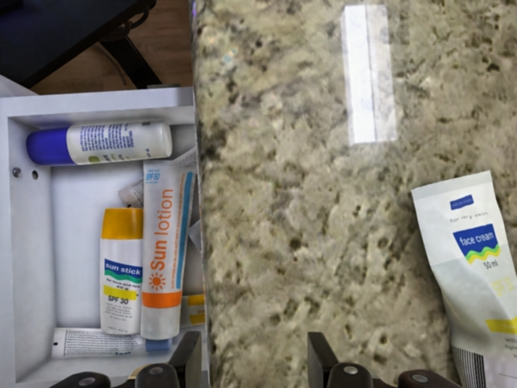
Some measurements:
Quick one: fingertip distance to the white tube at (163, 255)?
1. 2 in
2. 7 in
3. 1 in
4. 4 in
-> 2. 7 in
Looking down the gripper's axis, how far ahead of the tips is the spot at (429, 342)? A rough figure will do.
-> 2 in
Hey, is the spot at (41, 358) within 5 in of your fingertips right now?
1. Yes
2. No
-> 2. No
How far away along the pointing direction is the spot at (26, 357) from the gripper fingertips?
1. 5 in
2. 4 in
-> 1. 5 in
